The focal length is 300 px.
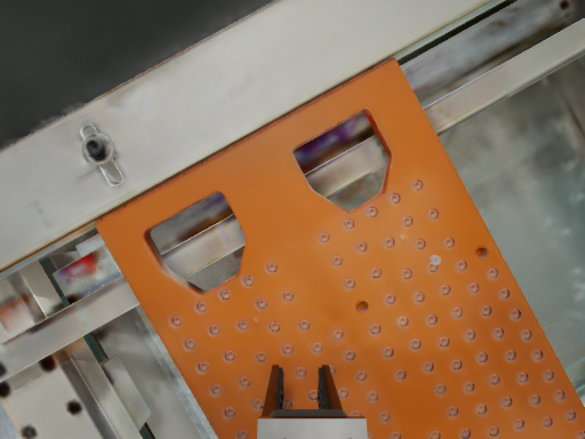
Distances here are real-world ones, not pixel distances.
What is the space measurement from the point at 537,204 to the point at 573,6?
8.76 inches

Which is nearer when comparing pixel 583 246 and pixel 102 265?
pixel 102 265

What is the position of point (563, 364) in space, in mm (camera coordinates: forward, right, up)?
(384, 349, -186)

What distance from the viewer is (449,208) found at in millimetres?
214

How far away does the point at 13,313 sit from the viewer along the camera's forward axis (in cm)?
23.2

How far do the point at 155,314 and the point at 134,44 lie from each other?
28.4 centimetres

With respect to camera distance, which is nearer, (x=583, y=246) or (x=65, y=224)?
(x=65, y=224)

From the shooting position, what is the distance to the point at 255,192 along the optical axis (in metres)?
0.210

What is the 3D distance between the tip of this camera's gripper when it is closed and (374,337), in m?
0.065

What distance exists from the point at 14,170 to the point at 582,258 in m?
0.595

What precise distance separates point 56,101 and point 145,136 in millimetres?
220

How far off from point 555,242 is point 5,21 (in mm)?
606

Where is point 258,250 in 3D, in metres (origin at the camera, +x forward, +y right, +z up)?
(0.211, -0.024, -0.022)

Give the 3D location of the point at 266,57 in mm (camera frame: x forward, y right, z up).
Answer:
(207, -18, 112)

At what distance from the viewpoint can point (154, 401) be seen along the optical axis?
312mm

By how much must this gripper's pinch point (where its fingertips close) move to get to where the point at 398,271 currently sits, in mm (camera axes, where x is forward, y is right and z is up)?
(34, 71, 62)

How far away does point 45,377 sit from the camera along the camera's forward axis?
0.766 ft

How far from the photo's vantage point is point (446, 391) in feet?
0.708

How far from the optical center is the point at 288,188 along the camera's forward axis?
21.1 centimetres

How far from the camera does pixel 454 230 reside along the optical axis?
0.214m

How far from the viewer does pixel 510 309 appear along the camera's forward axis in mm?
216

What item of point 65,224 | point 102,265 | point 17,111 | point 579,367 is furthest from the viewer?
point 579,367

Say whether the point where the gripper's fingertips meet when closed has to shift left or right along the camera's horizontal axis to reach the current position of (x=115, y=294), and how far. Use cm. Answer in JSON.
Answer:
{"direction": "left", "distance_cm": 13.5}

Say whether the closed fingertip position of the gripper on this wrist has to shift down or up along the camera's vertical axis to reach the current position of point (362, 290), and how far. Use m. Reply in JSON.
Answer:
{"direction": "up", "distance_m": 0.048}

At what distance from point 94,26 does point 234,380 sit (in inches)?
12.93

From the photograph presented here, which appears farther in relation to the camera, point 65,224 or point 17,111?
point 17,111

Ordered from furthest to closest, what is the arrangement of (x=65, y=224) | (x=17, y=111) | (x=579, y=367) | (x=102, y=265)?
1. (x=579, y=367)
2. (x=17, y=111)
3. (x=102, y=265)
4. (x=65, y=224)
